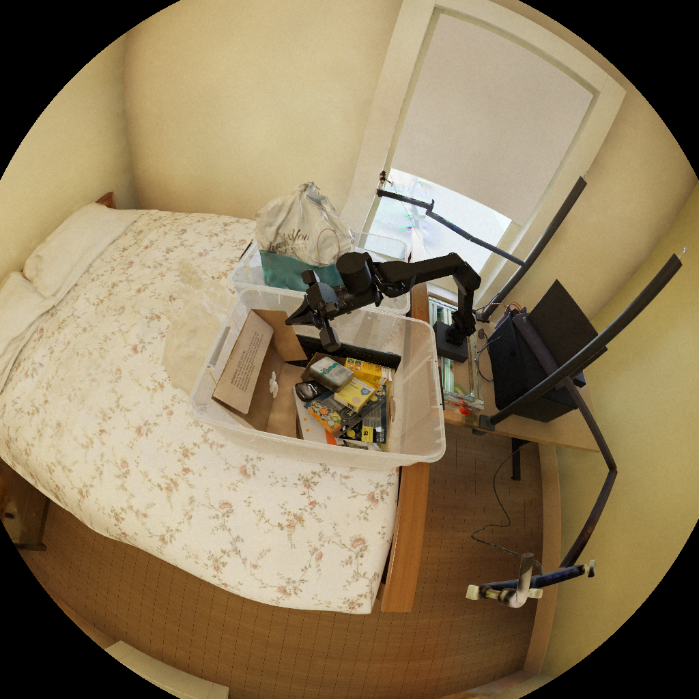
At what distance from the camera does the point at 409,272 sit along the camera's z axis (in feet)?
1.792

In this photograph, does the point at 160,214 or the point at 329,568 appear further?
the point at 160,214

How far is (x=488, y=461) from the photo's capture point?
1.592 meters

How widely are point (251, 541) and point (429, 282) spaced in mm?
1738

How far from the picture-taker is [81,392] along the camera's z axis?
0.566m

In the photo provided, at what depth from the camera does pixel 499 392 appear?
952mm

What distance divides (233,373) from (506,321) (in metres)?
1.081

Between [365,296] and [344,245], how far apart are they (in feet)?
0.933

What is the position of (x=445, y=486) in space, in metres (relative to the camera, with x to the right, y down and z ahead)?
(0.598, 0.854, 1.446)

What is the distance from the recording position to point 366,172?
1206 millimetres

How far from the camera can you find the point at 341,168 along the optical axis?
122.6 cm

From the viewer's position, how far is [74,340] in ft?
2.185

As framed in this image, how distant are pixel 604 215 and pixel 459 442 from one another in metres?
1.751

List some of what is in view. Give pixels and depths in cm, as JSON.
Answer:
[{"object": "small yellow box", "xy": [348, 396], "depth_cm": 71.6}, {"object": "orange carton", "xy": [371, 376], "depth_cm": 79.2}, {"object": "drawstring bag", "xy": [305, 222], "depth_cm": 73.5}, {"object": "flat printed packet", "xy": [333, 418], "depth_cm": 68.0}, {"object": "pillow", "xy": [68, 239], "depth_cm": 74.7}]

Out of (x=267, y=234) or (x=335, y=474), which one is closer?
(x=335, y=474)

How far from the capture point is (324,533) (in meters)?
0.575

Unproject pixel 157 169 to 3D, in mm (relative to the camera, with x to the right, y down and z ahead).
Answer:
(-1433, -1341, 1306)

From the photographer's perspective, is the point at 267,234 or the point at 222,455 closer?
the point at 222,455
